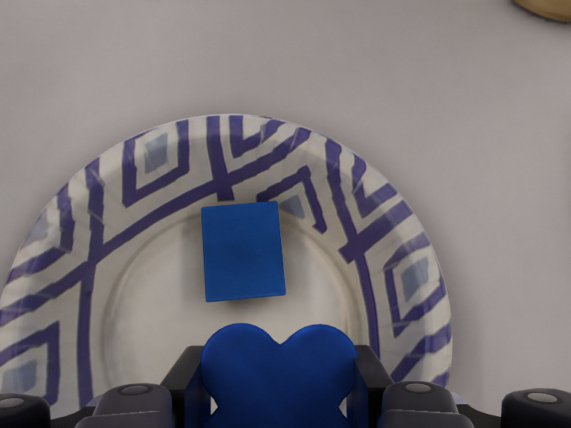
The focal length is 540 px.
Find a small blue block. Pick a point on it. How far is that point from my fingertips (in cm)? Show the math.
Where the fingertips would meet: at (279, 389), depth: about 13.6 cm
Small blue block: at (249, 269), depth: about 19.8 cm
Ahead = object depth - fingertip depth = 19.8 - 13.6 = 6.2 cm
Right of the fingertips: about -1.2 cm
Down from the fingertips: about -2.4 cm
Straight-line distance = sqrt(ahead^2 + right^2 + down^2) = sqrt(6.2^2 + (-1.2)^2 + (-2.4)^2) = 6.8 cm
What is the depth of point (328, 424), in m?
0.117
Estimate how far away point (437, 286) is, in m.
0.179
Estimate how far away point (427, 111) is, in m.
0.237
